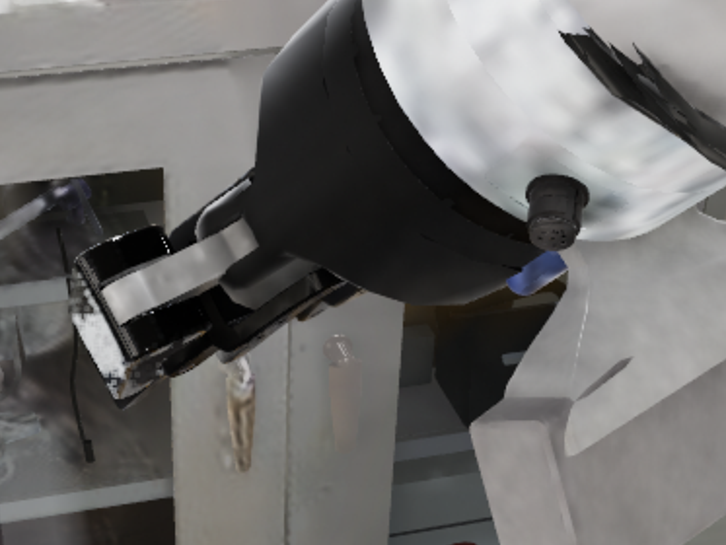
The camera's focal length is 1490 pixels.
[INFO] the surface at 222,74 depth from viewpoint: 1290 millimetres
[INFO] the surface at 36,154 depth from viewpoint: 1273 millimetres
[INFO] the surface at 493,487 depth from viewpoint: 272 millimetres
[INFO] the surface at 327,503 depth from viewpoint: 1573 millimetres
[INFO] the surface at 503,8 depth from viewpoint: 254 millimetres
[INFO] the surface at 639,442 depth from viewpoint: 277 millimetres
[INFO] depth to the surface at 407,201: 299 millimetres
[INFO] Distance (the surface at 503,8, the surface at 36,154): 1064 millimetres
